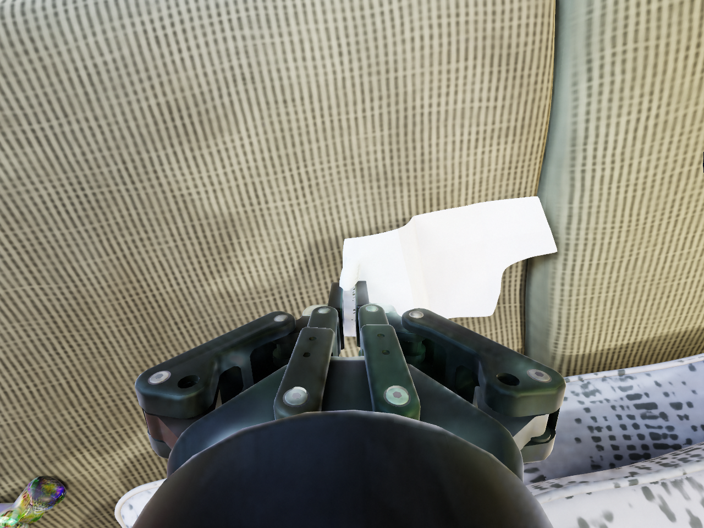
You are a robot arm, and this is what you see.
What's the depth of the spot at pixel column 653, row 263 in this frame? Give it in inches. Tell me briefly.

The spot at pixel column 653, row 263 has a depth from the camera of 8.8 in.

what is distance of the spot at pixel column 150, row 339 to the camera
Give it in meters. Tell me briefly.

In camera coordinates, the spot at pixel column 150, row 339 has a depth of 0.233 m.

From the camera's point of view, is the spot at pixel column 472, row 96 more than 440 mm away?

no

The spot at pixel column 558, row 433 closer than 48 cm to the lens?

yes

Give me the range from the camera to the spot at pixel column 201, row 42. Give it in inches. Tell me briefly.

Measured from the camera, the spot at pixel column 201, row 42 is 6.7 in away.

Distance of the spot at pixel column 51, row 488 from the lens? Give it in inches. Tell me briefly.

Measured from the camera, the spot at pixel column 51, row 488 is 9.7 in away.

